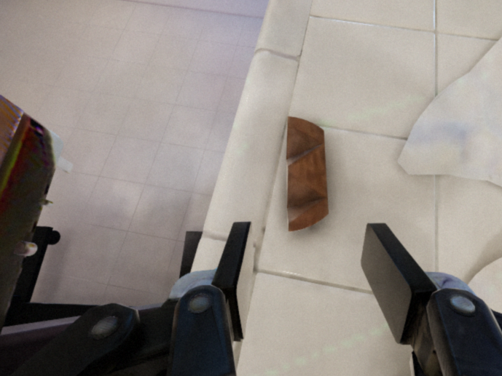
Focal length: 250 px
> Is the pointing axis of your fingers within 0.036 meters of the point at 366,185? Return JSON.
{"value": false}
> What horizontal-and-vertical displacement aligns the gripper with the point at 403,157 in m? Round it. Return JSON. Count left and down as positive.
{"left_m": -0.07, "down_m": -0.01}
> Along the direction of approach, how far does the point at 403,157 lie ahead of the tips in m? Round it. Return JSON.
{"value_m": 0.08}
